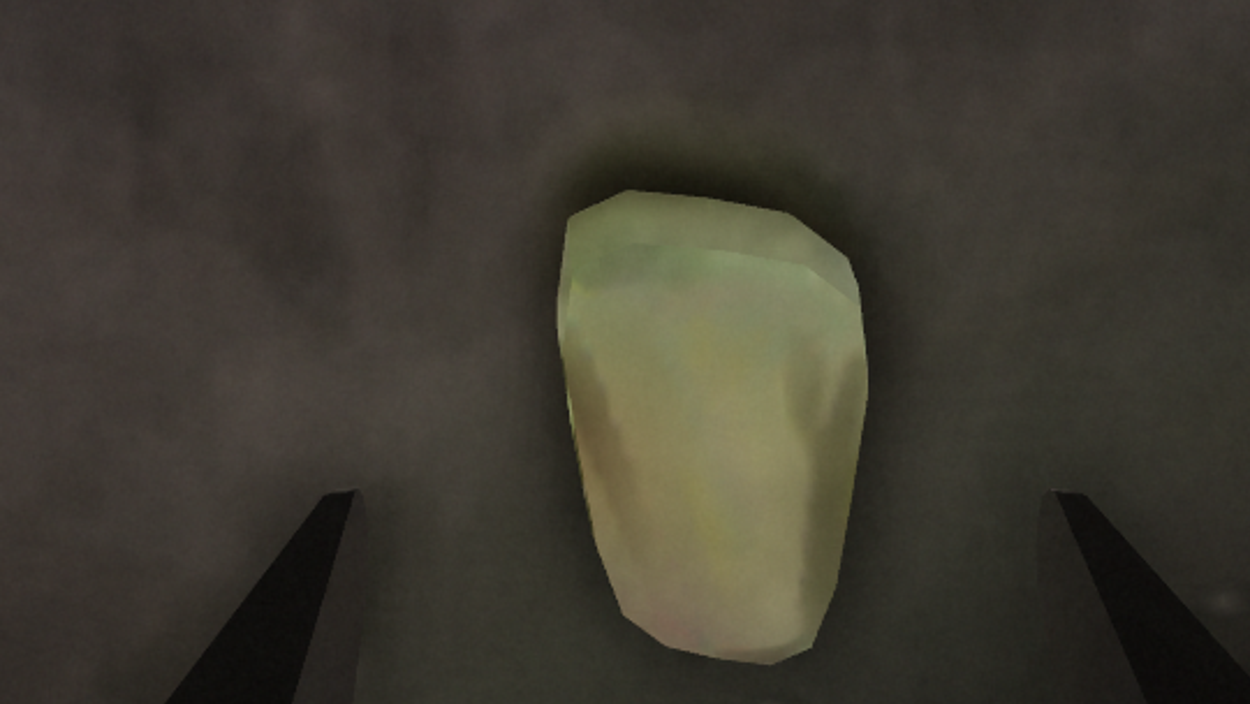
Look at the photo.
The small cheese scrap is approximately 0.018 metres in width.
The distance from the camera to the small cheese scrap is 0.113 metres.
